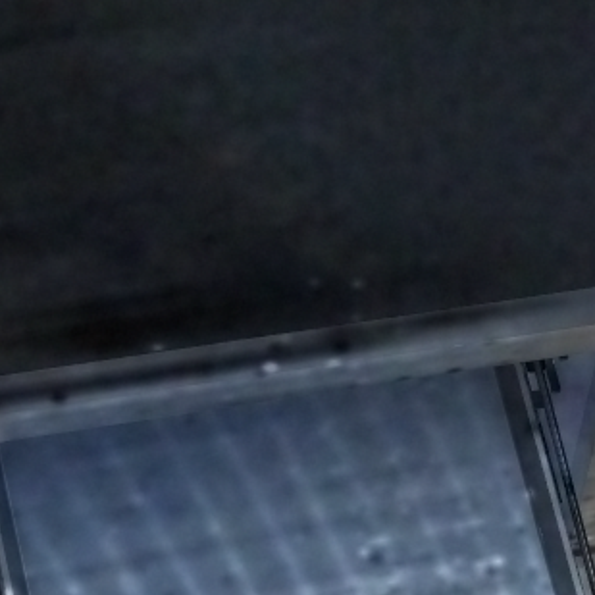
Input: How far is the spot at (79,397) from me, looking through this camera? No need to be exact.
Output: 1.3 metres
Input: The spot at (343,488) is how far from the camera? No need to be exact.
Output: 1.4 metres
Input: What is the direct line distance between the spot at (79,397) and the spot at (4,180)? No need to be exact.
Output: 0.1 metres
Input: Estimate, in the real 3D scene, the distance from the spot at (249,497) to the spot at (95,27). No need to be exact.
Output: 0.2 metres
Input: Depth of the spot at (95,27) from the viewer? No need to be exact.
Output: 1.4 metres
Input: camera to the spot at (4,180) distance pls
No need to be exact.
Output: 1.4 metres
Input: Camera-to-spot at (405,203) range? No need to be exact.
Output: 1.4 metres
